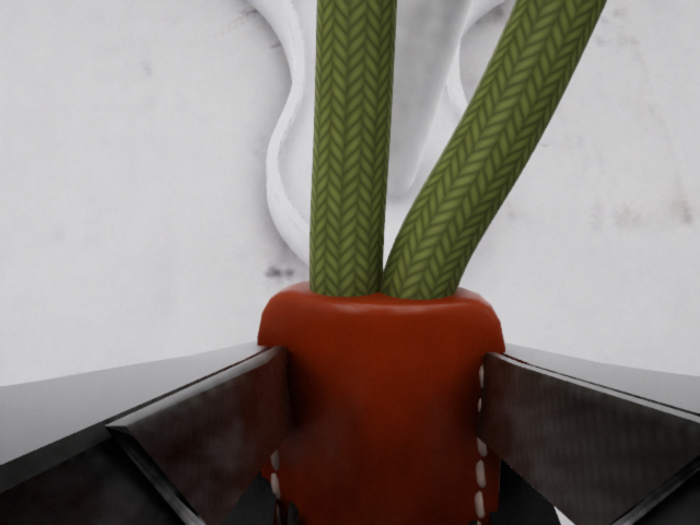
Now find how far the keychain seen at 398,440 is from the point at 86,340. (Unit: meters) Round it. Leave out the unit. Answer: 0.13
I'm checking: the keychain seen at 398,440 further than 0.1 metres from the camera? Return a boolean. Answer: False
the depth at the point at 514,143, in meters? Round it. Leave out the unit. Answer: 0.07
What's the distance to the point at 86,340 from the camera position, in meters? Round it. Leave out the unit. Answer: 0.19
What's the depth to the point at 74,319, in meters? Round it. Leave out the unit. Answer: 0.19
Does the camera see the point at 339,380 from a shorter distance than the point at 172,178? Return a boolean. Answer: True
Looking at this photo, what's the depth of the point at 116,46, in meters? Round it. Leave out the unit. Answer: 0.22
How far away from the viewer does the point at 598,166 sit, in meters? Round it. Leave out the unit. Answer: 0.22
